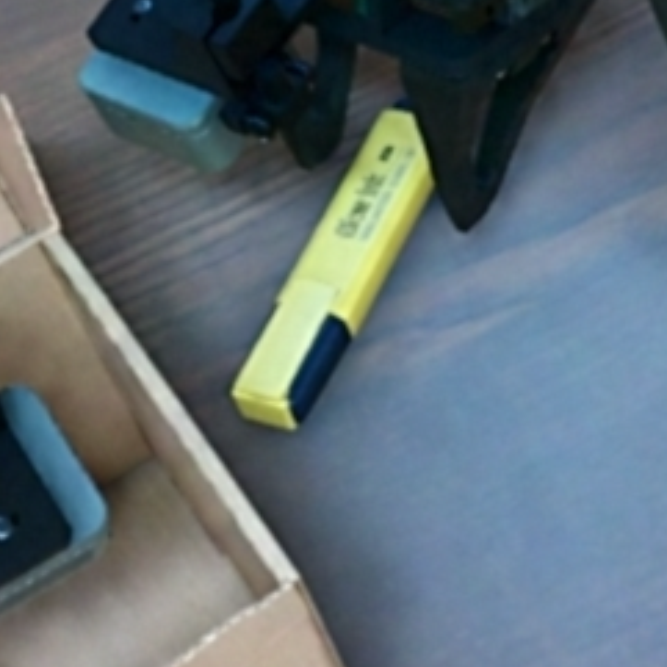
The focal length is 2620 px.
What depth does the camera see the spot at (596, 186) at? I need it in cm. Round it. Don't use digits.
Seventy-seven centimetres.
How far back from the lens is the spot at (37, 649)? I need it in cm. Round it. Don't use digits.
Seventy-two centimetres.
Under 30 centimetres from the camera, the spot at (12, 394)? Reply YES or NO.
NO.
